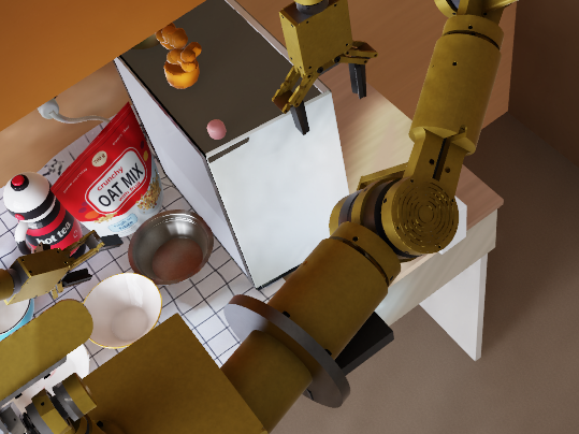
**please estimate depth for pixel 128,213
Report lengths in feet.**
5.6 feet

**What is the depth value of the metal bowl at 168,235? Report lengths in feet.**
5.7 feet

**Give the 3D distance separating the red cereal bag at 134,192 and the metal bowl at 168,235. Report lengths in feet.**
0.4 feet

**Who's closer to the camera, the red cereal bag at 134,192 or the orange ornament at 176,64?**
the orange ornament

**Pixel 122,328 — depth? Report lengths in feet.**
5.4 feet

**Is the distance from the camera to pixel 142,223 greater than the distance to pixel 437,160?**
yes

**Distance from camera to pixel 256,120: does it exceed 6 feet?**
no

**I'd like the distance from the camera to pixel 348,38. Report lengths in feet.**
4.0 feet

